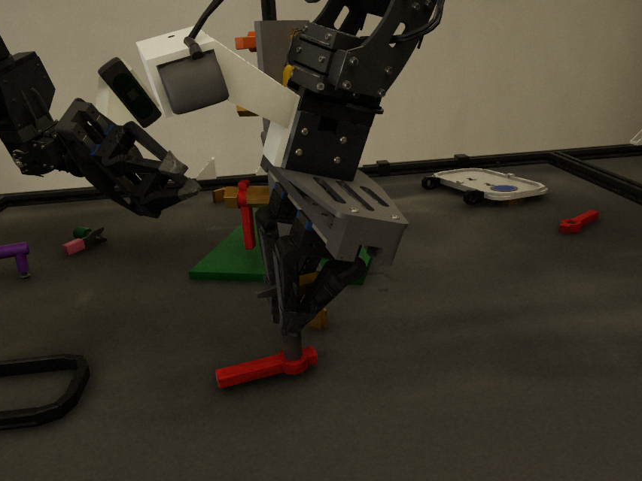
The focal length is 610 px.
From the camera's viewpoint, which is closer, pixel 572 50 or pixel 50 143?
pixel 50 143

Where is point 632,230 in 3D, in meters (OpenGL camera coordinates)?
(0.332, 0.011, -0.656)

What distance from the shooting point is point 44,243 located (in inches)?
28.93

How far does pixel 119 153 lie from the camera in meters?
0.591

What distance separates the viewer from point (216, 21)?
190.9 centimetres

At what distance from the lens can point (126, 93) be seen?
680mm

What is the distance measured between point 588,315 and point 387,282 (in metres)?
0.171

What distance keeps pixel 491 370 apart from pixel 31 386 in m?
0.317

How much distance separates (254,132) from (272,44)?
59.23 inches

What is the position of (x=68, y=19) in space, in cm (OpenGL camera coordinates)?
(-76.7, 67.2, -186.6)

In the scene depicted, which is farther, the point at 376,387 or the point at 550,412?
the point at 376,387

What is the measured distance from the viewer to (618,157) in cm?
98.0

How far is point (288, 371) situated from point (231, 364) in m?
0.049

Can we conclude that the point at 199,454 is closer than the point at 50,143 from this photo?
Yes

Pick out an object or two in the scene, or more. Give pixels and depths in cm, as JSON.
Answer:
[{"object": "clip", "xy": [74, 247], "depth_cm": 68.7}, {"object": "rounded white panel", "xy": [485, 184], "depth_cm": 82.5}, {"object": "lever", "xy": [249, 214], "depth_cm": 60.0}, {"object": "red bar", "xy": [290, 360], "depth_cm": 41.4}]

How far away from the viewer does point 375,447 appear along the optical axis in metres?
0.345

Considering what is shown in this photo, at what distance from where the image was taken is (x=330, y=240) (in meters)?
0.315

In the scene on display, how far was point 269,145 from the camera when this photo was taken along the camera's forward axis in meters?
0.353
